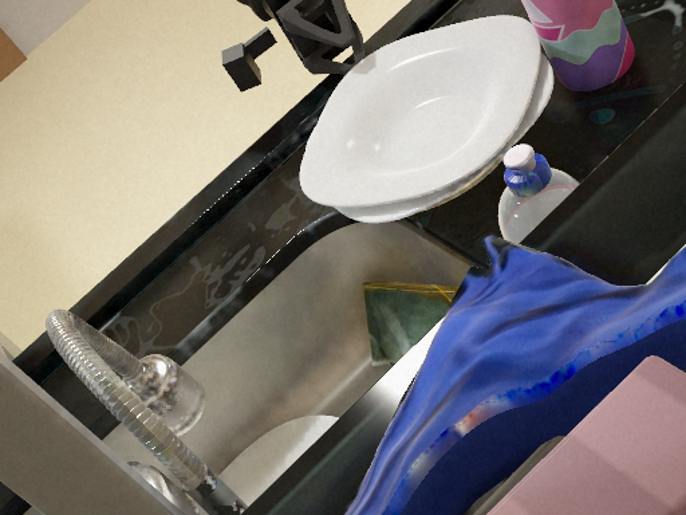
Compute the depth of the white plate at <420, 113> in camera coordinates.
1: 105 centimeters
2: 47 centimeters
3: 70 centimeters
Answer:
1
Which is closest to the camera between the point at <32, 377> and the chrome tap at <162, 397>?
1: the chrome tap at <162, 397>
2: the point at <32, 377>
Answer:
1
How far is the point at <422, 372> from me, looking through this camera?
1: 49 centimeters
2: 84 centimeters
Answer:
1
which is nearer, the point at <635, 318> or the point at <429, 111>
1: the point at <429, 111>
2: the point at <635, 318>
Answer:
2
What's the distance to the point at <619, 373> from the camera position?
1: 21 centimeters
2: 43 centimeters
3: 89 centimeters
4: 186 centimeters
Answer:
2
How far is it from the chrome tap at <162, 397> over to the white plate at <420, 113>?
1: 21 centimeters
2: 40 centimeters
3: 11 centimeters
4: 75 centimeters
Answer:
2
